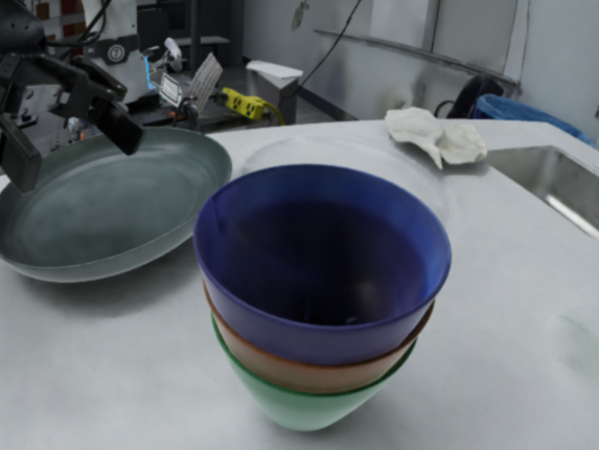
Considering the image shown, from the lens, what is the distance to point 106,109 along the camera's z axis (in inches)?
7.33

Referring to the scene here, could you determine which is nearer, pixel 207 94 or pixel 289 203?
pixel 289 203

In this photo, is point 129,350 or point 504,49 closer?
point 129,350

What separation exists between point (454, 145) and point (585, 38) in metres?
1.35

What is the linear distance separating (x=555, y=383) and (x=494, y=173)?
33.5 centimetres

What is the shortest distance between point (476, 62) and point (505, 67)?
0.20 m

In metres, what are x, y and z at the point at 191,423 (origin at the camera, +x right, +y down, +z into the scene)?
(-0.056, 0.102, 0.141)

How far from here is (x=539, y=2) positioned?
1.03 m

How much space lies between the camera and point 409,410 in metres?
0.15

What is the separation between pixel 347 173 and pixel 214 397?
0.438 ft

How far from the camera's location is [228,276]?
0.392ft

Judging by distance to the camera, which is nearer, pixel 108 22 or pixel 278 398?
pixel 278 398

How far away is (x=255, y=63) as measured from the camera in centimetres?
164.1

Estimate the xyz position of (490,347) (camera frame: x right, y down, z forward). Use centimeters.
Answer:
(12.9, 8.5, 18.4)

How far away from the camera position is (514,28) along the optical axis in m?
1.23

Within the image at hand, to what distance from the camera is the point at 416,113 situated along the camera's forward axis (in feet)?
1.59

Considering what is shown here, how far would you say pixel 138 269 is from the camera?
22.6cm
